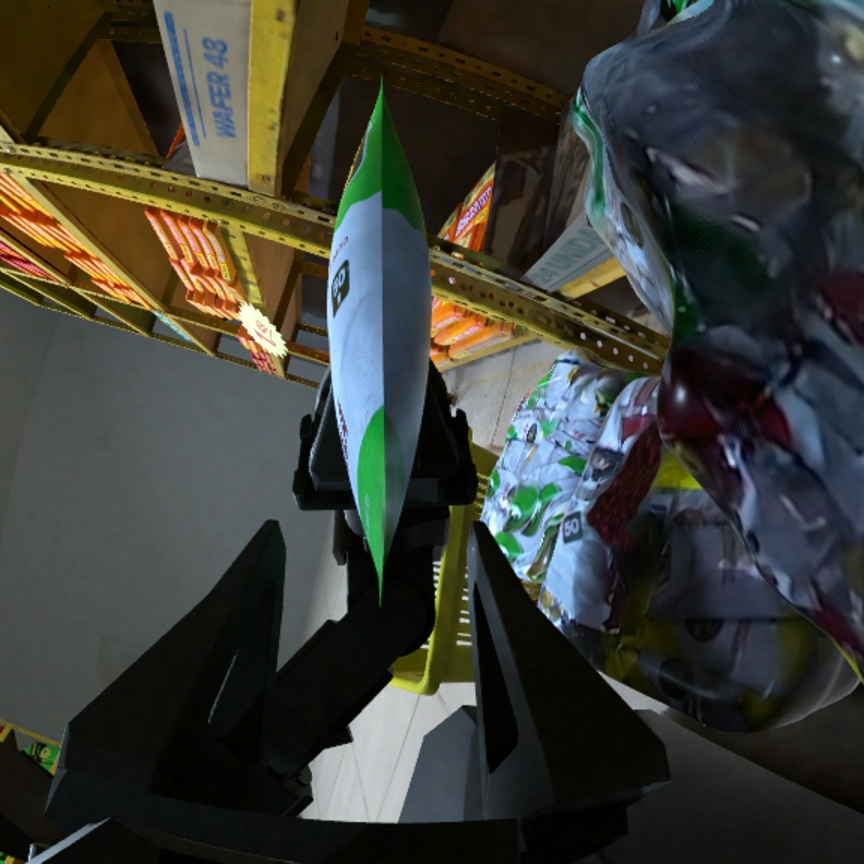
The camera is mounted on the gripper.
Operator: The green white snack bag seen at (369, 423): how wide?
Robot: The green white snack bag seen at (369, 423) is approximately 1.3 inches in width.
Operator: Can you tell how far the green white snack bag seen at (369, 423) is from the camera?
Robot: From the viewpoint of this photo, the green white snack bag seen at (369, 423) is 4.9 inches away.
